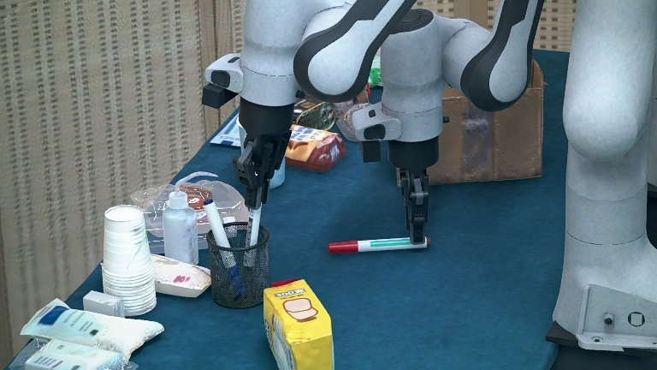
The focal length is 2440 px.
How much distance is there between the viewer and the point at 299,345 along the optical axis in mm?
3173

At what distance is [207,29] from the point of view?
4.64 meters

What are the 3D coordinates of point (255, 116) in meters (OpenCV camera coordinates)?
(-0.099, -0.094, 3.320)

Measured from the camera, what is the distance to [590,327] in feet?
10.96

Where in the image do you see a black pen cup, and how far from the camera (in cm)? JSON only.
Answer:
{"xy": [243, 300], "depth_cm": 345.8}

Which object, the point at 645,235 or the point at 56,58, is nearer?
the point at 645,235

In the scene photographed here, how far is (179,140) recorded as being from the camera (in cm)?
471.3

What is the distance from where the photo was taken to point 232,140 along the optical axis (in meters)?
3.98

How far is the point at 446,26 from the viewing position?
3.49 metres

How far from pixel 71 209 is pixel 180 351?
4.412ft

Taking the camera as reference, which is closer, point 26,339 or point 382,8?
point 382,8

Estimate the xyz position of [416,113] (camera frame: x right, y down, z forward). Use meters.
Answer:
(0.125, -0.102, 3.492)

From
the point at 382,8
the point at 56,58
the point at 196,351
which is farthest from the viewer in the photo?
the point at 56,58

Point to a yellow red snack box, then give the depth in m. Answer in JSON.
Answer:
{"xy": [298, 333], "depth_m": 3.192}

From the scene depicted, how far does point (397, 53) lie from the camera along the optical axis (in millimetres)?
3458

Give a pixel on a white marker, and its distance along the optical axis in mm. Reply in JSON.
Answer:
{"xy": [402, 245], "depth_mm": 3615}

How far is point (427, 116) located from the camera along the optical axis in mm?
3499

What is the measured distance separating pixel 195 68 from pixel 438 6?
19.16 inches

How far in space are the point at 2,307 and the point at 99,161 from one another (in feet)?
1.09

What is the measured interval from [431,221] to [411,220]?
16.0 cm
